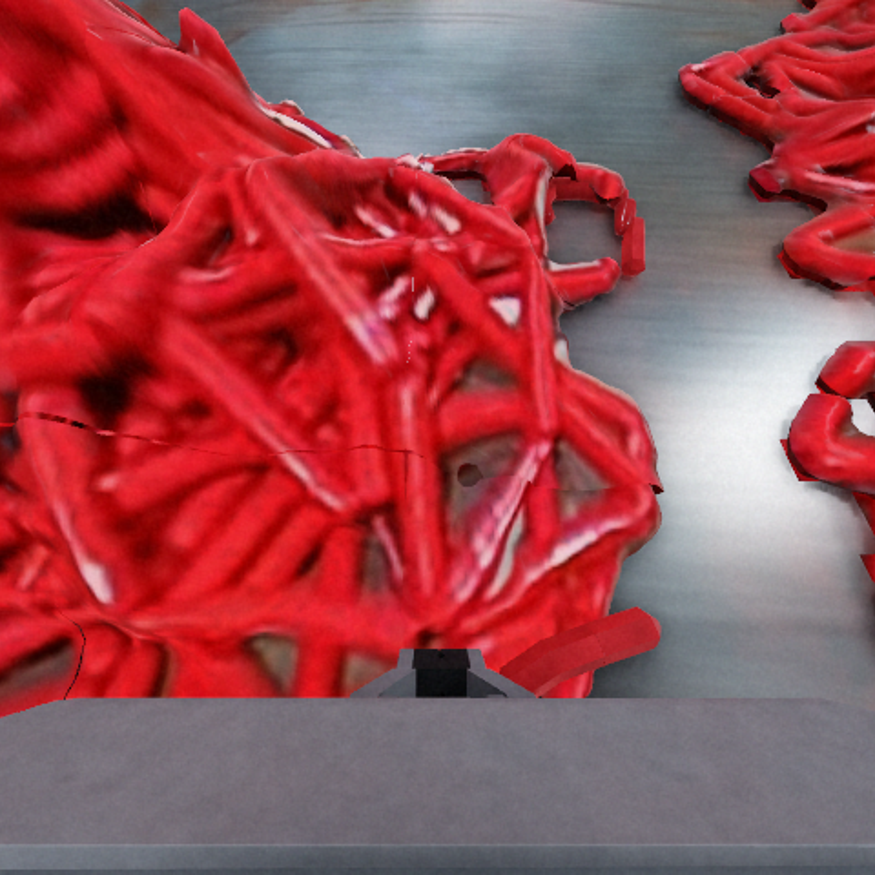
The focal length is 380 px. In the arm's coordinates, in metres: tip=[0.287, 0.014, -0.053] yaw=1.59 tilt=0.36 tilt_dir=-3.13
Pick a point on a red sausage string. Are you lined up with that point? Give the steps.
Red sausage string: pixel (598, 648)
Where the gripper would land: (439, 665)
Offset right in the picture ≈ 0.061 m
Offset up in the picture ≈ 0.007 m
Picture right, in the arm's axes = (cos(yaw), sin(yaw)) = (cos(1.59), sin(1.59)) = (-0.019, 1.000)
Picture up, in the arm's axes = (-sin(yaw), cos(yaw)) = (-1.000, -0.019)
Move = offset right × picture right + offset up × picture up = 0.061 × (-0.019, 1.000) + 0.007 × (-1.000, -0.019) = (-0.008, 0.061) m
Goal = tip + move = (0.287, 0.014) + (-0.008, 0.061) = (0.279, 0.075) m
Distance to move = √((-0.008)² + 0.061²) = 0.062 m
Lined up (within 0.02 m)? 0.062 ≥ 0.02, so no
